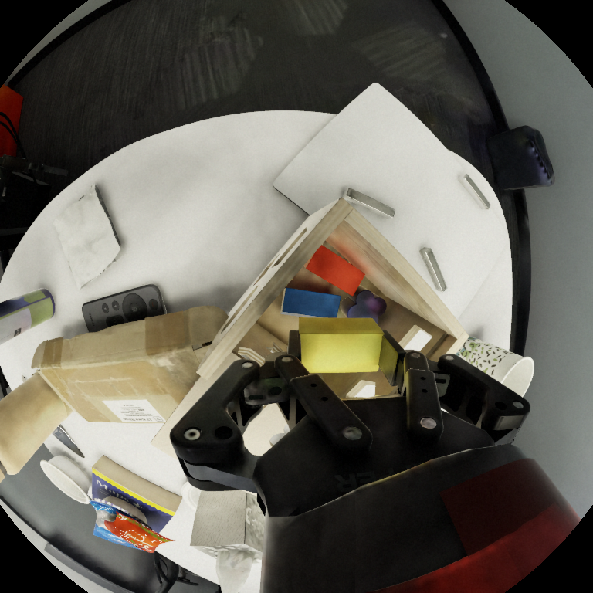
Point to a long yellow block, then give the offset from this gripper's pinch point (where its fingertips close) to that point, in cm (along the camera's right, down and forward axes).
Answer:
(333, 338), offset (-0.5, -0.4, -1.5)

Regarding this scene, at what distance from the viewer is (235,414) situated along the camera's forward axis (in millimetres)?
90

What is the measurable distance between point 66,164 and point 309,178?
1.506m

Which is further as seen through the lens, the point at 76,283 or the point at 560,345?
the point at 560,345

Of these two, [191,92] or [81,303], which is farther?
[191,92]

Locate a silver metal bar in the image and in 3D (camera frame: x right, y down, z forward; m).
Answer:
(466, 179), at (0.220, -0.151, 0.245)

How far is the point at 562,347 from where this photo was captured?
34.06 inches

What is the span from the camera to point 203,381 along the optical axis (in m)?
0.158

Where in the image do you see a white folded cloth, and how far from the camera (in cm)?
[101, 247], 23.9 cm

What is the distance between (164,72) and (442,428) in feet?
5.000

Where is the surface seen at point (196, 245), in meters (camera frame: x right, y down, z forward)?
(-0.113, -0.058, 0.262)

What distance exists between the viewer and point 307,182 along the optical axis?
250 millimetres

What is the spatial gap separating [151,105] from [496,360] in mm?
1490

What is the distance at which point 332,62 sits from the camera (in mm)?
825

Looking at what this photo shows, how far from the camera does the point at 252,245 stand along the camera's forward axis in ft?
0.880

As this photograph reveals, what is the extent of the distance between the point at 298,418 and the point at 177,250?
9.46 inches

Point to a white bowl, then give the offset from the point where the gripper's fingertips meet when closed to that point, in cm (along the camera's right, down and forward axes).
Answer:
[76,470], offset (-54.5, 37.9, 15.1)

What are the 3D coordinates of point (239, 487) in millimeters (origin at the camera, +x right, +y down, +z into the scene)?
(-18, 60, 61)

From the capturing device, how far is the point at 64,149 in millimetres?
777

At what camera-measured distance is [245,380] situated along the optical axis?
0.099 meters

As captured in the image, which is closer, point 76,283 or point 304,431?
point 304,431
